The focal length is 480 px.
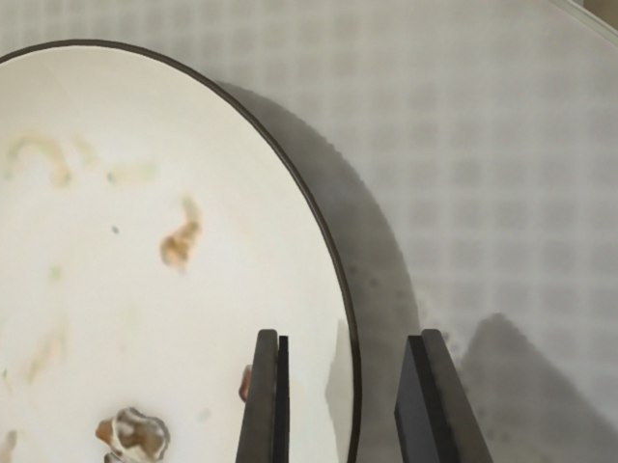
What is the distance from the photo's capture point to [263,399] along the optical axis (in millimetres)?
89

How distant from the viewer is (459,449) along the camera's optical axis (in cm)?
8.1

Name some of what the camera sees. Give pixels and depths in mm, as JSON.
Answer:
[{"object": "food scrap", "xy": [128, 441], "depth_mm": 169}]

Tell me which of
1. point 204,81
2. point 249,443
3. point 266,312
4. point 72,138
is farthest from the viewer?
point 72,138

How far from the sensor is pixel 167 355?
0.559ft

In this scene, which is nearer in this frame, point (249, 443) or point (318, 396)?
point (249, 443)

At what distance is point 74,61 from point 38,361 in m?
0.12

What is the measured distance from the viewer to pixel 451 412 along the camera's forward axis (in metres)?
0.09

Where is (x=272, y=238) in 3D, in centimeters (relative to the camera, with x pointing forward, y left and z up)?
(15.3, 1.2, -0.2)

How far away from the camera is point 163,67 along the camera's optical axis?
0.462 ft

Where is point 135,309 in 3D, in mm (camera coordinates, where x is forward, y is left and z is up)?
(175, 64, -29)

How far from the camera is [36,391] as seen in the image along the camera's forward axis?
19.0cm

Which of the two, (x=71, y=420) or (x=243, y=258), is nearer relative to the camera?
(x=243, y=258)

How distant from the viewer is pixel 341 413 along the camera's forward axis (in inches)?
5.16

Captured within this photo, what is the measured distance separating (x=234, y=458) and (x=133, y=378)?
0.05 meters

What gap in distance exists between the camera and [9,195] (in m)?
0.19

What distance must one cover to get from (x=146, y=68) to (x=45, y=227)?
8.4cm
